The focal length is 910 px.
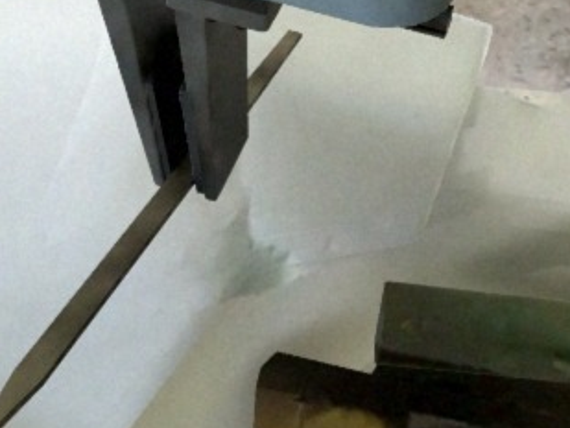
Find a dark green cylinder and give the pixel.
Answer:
[458,318]

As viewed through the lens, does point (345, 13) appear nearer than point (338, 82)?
Yes

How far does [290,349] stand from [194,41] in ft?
0.517

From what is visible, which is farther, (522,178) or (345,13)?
(522,178)

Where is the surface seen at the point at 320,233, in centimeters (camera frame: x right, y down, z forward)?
(1.3, 0.7, 34.0)

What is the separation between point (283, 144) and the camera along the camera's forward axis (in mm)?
374

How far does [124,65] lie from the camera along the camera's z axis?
0.270 metres

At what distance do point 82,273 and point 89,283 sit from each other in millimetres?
48

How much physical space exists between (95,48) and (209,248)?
134 mm

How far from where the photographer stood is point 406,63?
0.429m

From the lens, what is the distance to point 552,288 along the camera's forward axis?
0.412 metres

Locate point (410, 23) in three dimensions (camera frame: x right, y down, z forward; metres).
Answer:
(0.029, -0.045, 0.211)

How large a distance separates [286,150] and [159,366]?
114mm

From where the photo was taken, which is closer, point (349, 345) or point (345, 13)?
point (345, 13)

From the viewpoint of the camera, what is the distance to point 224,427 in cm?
33.9

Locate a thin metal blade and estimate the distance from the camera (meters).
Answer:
(15, 388), 0.238 meters

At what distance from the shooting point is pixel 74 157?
358 millimetres

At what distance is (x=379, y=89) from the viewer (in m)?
0.410

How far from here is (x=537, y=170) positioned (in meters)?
0.403
